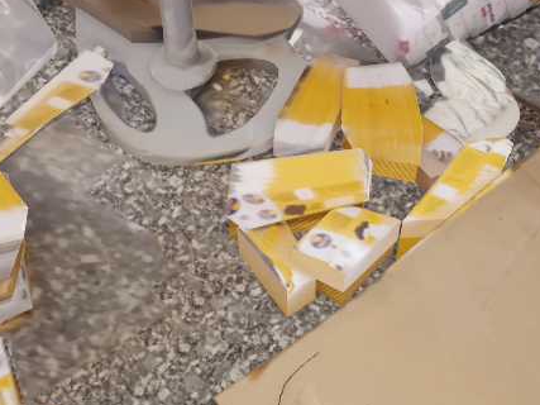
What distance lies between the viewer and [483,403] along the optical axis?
129.6 centimetres

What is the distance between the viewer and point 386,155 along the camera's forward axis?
1.626m

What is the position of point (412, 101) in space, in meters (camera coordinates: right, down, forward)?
(0.243, -0.172, 1.666)

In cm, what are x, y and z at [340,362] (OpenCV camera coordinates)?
(9.6, 21.7, 132.5)

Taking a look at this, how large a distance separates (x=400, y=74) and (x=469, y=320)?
513 millimetres

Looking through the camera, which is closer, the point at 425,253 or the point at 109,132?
the point at 425,253

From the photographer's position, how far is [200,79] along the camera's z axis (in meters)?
1.760

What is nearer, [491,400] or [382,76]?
[491,400]

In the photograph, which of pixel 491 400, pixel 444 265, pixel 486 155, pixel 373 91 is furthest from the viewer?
pixel 373 91

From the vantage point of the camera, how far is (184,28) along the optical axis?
5.501 feet

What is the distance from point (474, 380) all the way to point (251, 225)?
1.396ft

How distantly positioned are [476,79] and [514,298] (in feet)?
1.767

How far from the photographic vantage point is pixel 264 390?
1.297m

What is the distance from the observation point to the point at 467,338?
134.9 centimetres

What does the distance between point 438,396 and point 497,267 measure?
0.732 ft

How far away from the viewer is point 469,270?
4.620ft

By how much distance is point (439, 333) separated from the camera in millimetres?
1353
